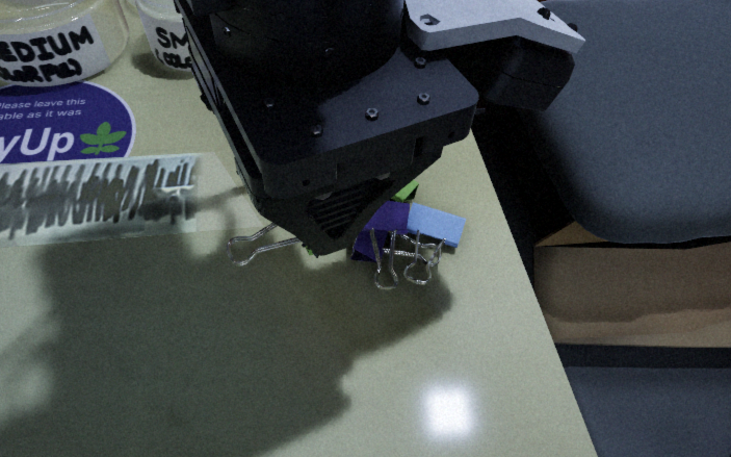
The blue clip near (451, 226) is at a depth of 291 mm.
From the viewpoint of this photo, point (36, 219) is 293 mm away.
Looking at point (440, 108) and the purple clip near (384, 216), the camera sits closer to point (440, 108).
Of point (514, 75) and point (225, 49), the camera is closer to point (225, 49).
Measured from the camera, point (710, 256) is 559 mm away.
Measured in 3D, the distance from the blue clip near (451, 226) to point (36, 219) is 235 mm.
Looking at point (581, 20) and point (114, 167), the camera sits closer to point (114, 167).
